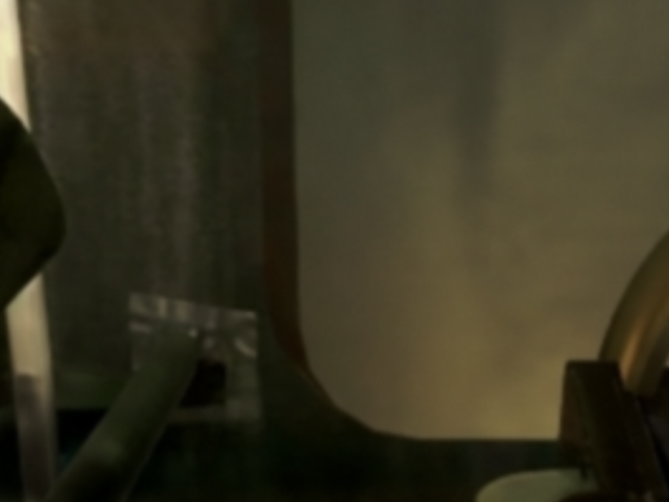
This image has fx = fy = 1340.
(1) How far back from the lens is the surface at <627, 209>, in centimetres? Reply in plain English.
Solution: Its depth is about 25.6 centimeters.
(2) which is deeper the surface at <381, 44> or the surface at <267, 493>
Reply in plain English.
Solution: Probably the surface at <267, 493>.
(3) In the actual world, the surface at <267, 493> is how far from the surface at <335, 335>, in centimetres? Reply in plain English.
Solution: Around 91.0 centimeters.
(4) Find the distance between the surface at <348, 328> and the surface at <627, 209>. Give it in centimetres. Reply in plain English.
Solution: approx 5.8 centimeters
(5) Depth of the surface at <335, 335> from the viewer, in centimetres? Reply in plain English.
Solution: Depth: 26.2 centimeters.
